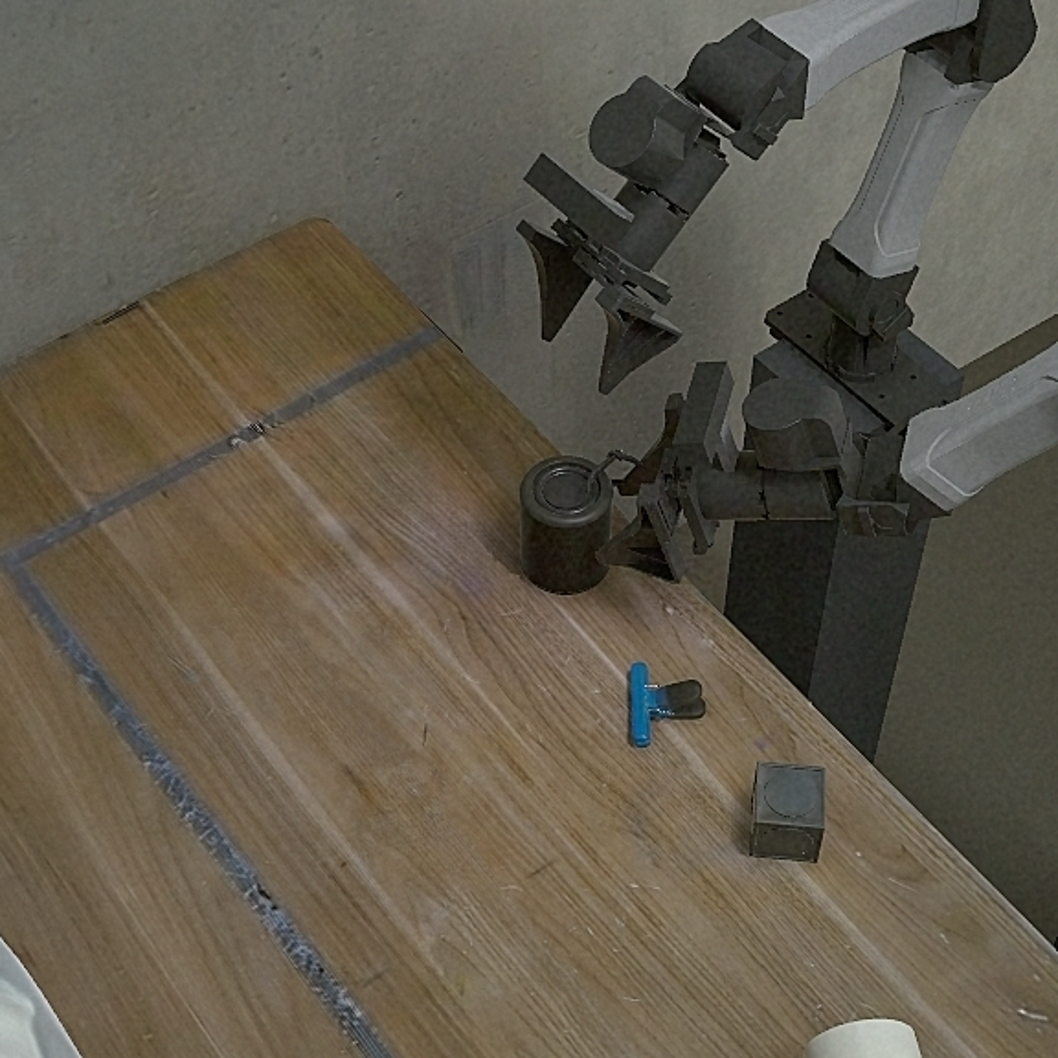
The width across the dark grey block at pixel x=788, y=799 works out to 0.06 meters.
